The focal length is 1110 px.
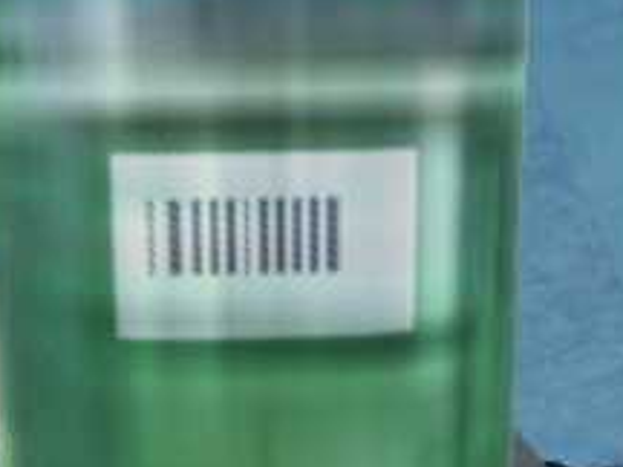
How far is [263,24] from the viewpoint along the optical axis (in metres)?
0.098

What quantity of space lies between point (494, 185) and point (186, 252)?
3.1cm

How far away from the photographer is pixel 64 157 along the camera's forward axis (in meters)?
0.101

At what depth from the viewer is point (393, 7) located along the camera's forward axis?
9.9cm

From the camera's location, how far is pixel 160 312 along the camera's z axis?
10.2cm

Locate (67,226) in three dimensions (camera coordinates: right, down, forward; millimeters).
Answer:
(-23, -1, 102)

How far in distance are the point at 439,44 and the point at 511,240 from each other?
0.024 m

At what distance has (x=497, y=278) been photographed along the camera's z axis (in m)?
0.113

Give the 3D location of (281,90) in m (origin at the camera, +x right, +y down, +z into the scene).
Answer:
(-0.003, -0.013, 0.099)

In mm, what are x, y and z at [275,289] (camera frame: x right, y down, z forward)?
(-3, 5, 102)

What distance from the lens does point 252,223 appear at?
10.1 centimetres

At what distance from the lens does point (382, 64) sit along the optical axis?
0.100m

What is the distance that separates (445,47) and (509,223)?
0.021 m

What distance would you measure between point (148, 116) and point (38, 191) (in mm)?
14

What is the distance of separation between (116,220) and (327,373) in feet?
0.080

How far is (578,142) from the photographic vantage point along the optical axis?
368 millimetres

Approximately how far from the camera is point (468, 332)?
110 millimetres

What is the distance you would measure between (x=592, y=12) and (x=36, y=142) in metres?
0.274
